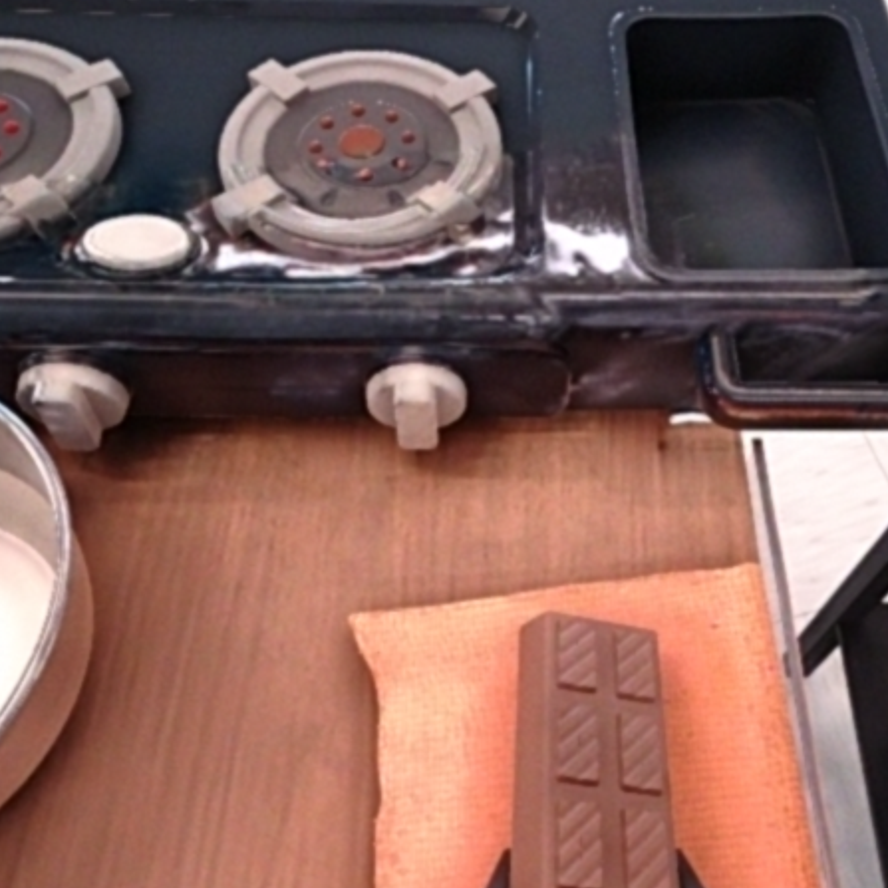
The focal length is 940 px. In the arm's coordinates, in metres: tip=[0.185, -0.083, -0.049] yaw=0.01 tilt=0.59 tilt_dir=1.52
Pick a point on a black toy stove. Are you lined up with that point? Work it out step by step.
Black toy stove: pixel (277, 239)
Spot straight below the gripper: (590, 879)
Offset right in the image ≈ -0.085 m
Offset up in the image ≈ 0.150 m
Image right, in the arm's axes = (cos(yaw), sin(yaw)) = (cos(0.01), sin(0.01)) = (1.000, 0.010)
Image up, in the arm's axes = (-sin(yaw), cos(yaw)) = (-0.010, 1.000)
Move = offset right × image right + offset up × image up = -0.085 × (1.000, 0.010) + 0.150 × (-0.010, 1.000) = (-0.087, 0.149) m
New position = tip + move = (0.185, -0.083) + (-0.087, 0.149) = (0.098, 0.066) m
Distance to move = √((-0.087)² + 0.149²) = 0.173 m
Lined up (within 0.02 m)? 0.173 ≥ 0.02, so no
